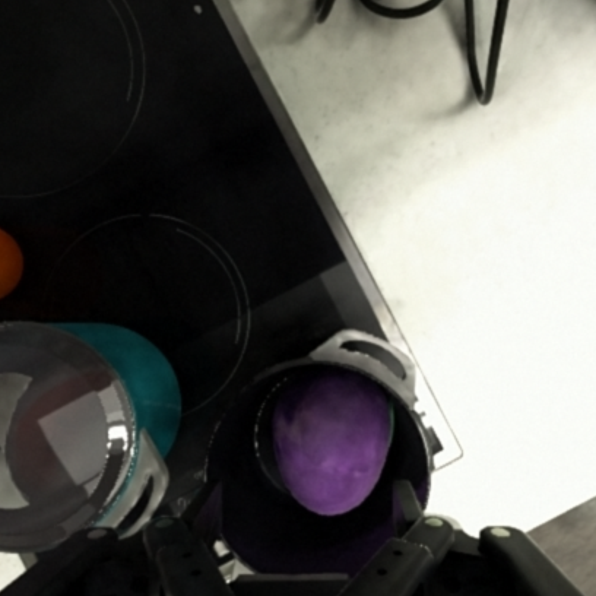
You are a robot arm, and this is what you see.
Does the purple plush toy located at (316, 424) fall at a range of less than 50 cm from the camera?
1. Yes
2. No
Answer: 1
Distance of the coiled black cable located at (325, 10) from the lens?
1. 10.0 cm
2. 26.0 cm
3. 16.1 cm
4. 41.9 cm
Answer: 2
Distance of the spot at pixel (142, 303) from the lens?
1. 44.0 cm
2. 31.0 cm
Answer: 2
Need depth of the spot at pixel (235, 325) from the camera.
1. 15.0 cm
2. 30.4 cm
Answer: 2
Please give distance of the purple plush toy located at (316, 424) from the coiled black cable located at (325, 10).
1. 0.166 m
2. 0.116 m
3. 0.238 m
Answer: 3
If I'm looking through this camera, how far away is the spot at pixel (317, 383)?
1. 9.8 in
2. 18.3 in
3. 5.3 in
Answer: 1
